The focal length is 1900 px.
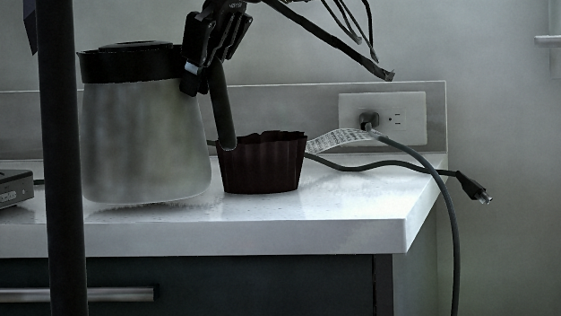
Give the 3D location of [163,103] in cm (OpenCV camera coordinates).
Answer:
(-13.3, -6.2, 216.6)

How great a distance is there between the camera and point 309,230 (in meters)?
2.07

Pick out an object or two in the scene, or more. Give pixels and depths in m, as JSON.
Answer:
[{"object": "paper filter", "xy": [280, 163], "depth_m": 2.295}, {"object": "steel carafe", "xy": [158, 136], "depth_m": 2.161}, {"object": "power cord", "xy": [362, 169], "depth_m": 2.483}]

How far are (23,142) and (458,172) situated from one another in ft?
2.29

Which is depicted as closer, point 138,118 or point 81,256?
point 81,256

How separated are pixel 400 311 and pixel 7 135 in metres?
0.84

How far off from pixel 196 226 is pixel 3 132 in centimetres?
76.1

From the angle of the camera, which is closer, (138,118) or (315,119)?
(138,118)

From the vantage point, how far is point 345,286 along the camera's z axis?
2.09 meters

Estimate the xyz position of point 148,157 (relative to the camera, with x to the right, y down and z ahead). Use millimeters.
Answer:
(-150, -1, 2157)

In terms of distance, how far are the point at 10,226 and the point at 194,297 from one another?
221mm

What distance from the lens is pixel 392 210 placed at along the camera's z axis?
6.945 feet

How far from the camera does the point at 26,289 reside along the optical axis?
2.12 metres

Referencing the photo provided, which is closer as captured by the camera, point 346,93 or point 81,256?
point 81,256

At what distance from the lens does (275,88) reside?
270.3 centimetres

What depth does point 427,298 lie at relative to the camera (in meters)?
2.53

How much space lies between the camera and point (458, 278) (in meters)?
2.33

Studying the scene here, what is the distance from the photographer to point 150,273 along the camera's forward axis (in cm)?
212.2
